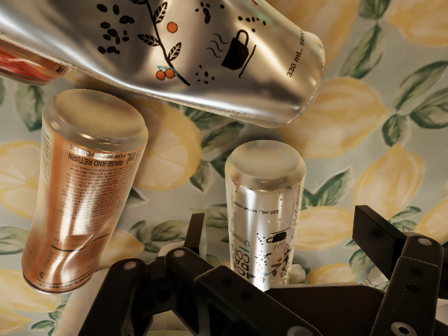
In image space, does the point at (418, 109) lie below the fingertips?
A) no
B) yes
A

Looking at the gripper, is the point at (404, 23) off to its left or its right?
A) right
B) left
A

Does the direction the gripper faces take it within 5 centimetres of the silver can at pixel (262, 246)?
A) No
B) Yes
B

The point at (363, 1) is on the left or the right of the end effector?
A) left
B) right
B

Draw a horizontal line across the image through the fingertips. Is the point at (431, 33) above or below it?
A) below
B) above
B

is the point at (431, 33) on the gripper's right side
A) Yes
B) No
A

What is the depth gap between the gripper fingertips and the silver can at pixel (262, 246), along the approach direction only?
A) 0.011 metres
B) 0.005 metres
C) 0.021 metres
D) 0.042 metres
C

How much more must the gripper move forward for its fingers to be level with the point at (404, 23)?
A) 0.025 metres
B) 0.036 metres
B

